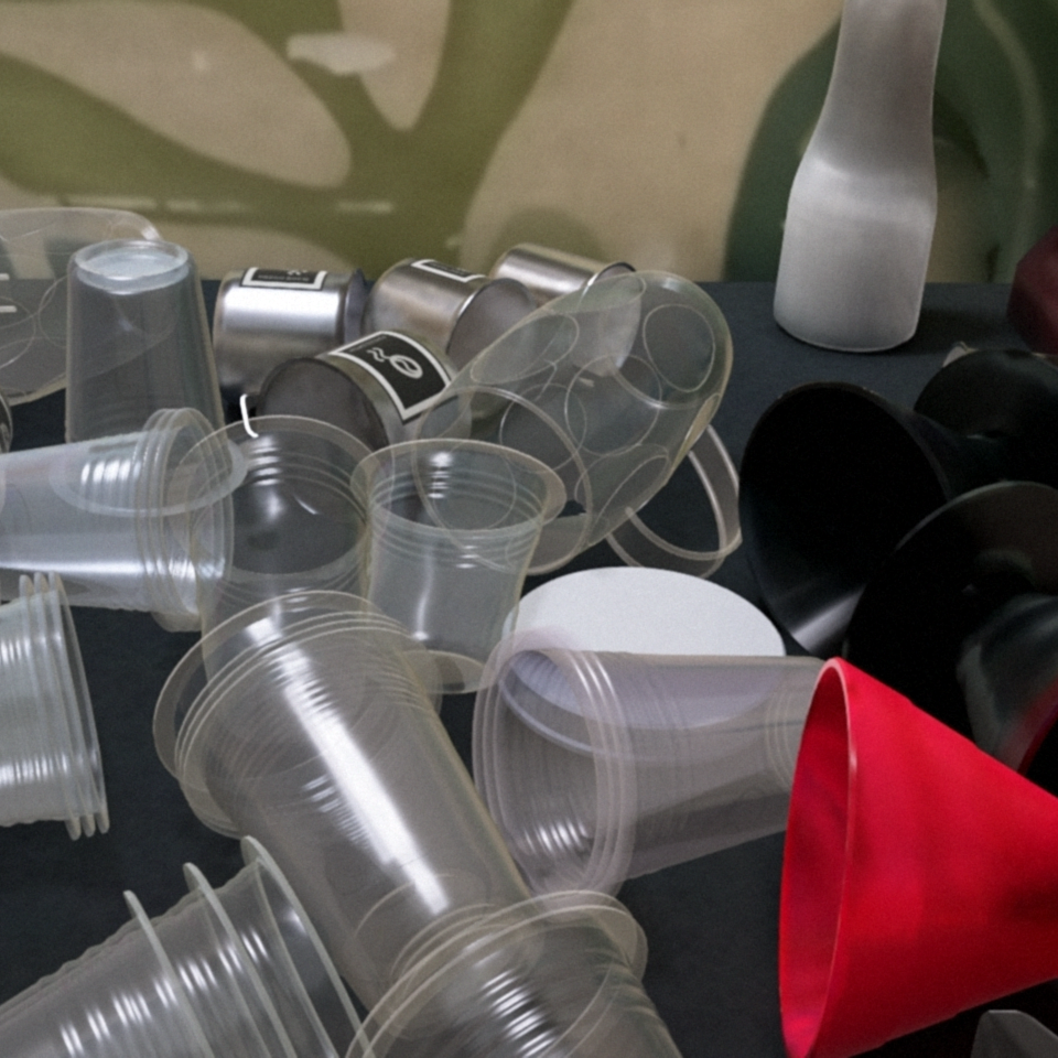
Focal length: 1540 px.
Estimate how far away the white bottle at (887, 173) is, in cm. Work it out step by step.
Actual size: about 5.9 cm
Endpoints: (801, 161), (936, 181)
Size in the image = sqrt((936 - 801)^2 + (181 - 161)^2) = 136 px
Distance from the camera = focal length * actual size / size in the image = 1540 * 5.9 / 136 = 66.8 cm
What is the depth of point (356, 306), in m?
0.63
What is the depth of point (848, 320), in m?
0.68
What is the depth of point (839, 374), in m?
0.67
